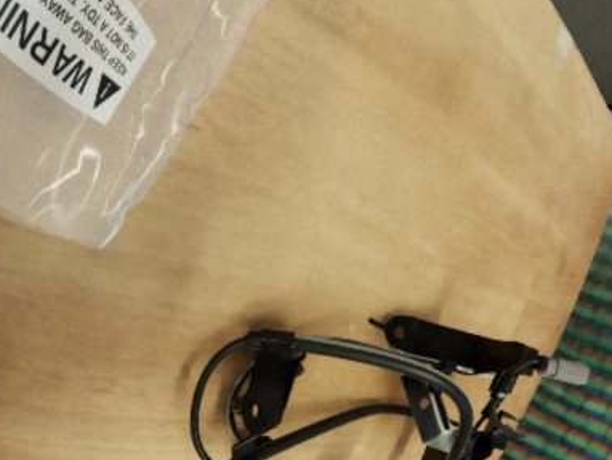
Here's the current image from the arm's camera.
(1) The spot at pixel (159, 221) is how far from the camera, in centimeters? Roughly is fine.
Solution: 18 cm
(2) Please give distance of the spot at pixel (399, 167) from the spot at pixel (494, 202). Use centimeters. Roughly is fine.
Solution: 11 cm
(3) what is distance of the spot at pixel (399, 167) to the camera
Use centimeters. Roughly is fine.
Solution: 24 cm
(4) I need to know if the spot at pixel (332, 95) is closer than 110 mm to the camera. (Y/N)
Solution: N
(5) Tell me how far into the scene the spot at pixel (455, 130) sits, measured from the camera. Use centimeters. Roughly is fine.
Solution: 26 cm
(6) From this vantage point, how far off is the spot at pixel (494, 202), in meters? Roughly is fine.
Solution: 0.30 m
